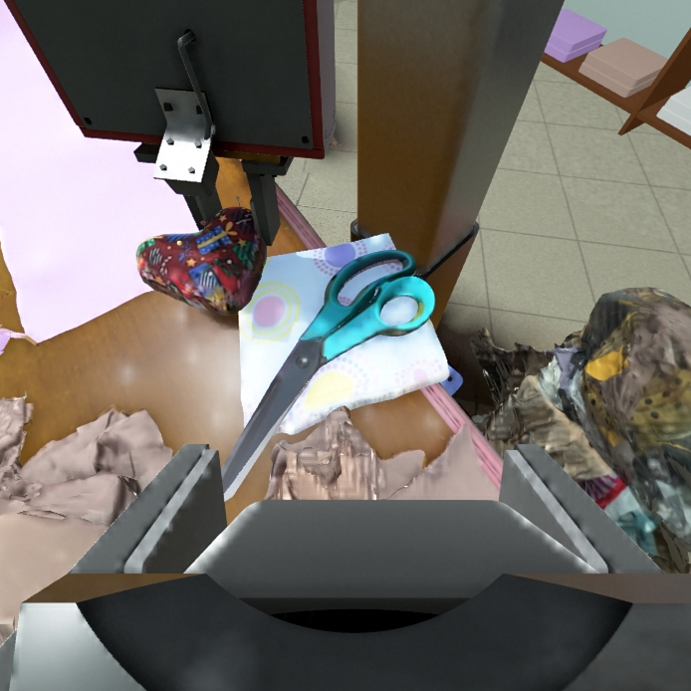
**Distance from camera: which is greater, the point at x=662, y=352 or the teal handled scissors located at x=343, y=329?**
point at x=662, y=352

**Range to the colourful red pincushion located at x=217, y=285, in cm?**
23.8

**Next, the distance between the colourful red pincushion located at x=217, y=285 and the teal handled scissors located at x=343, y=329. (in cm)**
9.1

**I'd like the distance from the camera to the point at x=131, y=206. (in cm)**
35.6

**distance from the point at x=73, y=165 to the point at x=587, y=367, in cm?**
86.1

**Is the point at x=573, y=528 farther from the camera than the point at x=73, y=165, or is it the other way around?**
point at x=73, y=165

